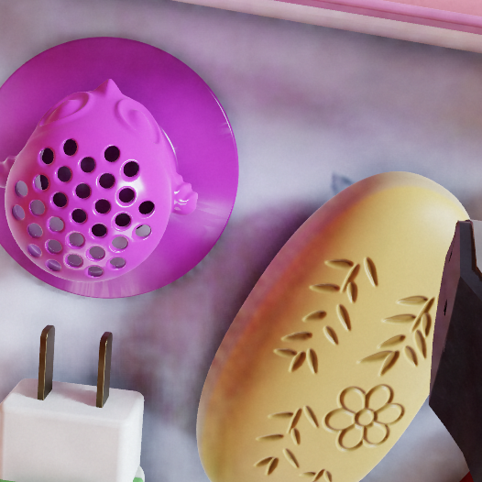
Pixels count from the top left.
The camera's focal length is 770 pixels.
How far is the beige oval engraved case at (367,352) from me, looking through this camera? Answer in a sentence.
I'd estimate 15.0 cm.
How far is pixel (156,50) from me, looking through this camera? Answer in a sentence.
I'd estimate 16.5 cm.
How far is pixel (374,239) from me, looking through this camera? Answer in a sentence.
I'd estimate 14.7 cm.
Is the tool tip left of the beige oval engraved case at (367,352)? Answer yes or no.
yes
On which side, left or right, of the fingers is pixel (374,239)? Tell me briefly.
Right.
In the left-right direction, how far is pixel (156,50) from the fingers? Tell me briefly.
Just about 0.8 cm left.
